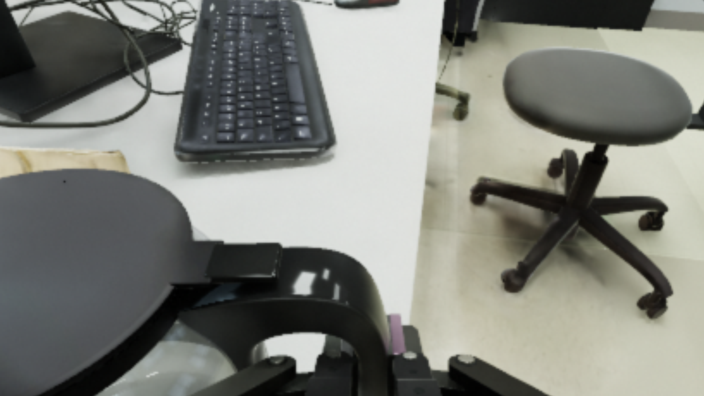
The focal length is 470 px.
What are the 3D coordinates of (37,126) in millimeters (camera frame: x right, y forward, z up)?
(-313, 489, 69)

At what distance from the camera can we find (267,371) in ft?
0.485

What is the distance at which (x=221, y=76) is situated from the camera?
1.908 ft

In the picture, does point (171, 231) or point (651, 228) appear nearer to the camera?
point (171, 231)

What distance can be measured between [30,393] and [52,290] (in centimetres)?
3.5

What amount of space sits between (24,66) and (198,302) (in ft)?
1.995

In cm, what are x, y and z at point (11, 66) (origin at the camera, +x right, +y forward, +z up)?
(-40.8, 59.5, 15.6)

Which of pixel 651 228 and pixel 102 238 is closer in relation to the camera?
pixel 102 238

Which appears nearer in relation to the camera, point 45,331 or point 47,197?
point 45,331

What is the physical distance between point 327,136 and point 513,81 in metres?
0.797

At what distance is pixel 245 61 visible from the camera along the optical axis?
613 mm

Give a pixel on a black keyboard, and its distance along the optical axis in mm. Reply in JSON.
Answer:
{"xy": [271, 107], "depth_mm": 532}

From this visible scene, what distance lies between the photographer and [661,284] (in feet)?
3.626

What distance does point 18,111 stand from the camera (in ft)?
1.744

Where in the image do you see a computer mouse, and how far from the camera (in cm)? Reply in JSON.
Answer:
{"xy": [362, 0], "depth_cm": 82.8}

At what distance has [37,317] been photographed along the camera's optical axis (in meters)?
0.132

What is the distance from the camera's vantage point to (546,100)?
41.61 inches

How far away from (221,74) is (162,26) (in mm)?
233

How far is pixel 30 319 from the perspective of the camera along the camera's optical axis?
13.2 centimetres
